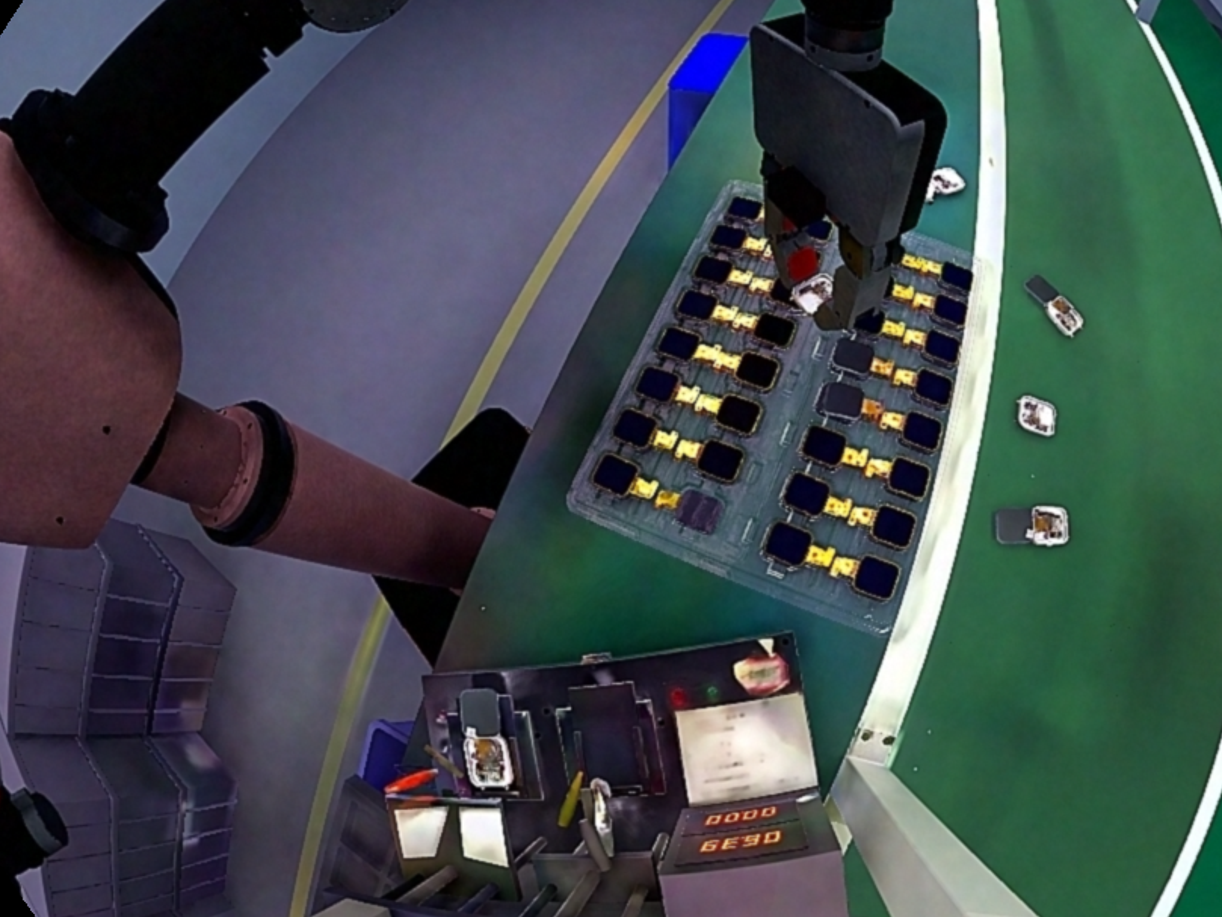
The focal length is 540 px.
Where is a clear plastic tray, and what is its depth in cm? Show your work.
Location: (698, 505)
Edges: (643, 337), (953, 456)
Span in the image = sqrt((953 - 643)^2 + (456 - 337)^2) = 332 px
Actual span ≈ 33.4 cm
Depth = focal length * actual span / span in the image = 540 * 33.4 / 332 = 54.3 cm
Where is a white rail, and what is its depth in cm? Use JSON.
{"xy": [988, 239], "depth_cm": 55.8}
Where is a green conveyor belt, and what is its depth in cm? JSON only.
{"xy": [1186, 467], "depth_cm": 44.0}
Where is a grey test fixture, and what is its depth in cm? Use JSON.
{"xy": [482, 911], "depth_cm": 25.9}
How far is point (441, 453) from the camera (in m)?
1.133
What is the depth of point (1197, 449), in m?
0.442
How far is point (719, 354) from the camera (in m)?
0.541
